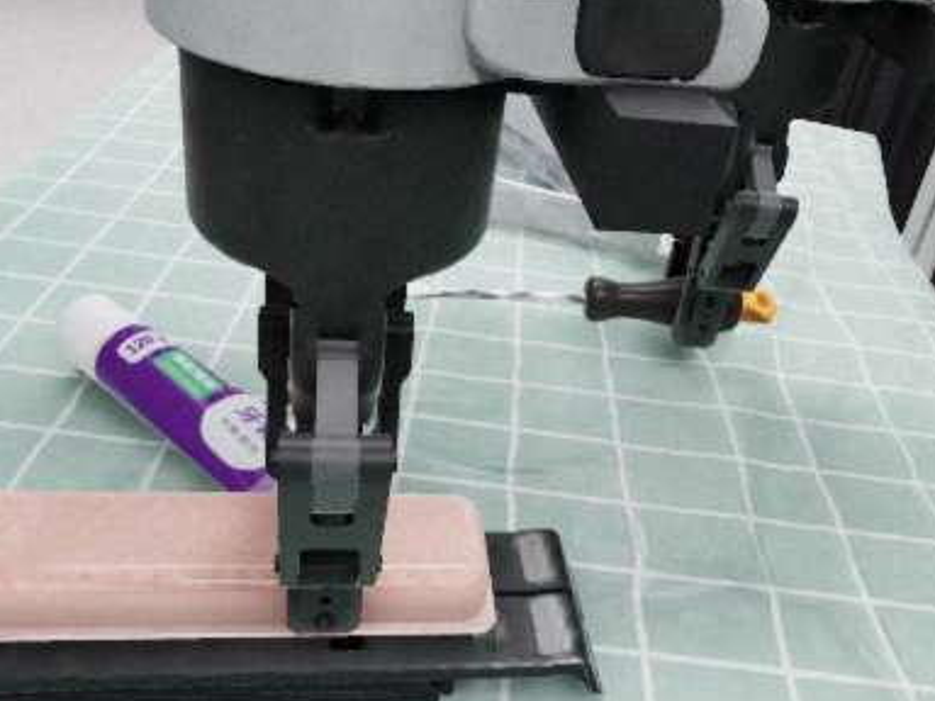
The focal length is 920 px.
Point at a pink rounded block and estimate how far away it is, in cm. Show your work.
Position in the image: (69, 558)
Edges: (51, 491), (51, 627)
Size in pixels = 627 - 491 = 136 px
Physical size ≈ 4.3 cm
Distance = focal length · physical size / size in pixels = 920 · 4.3 / 136 = 29.1 cm
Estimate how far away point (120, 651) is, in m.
0.28
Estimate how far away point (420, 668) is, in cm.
28.7
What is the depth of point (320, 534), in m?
0.21
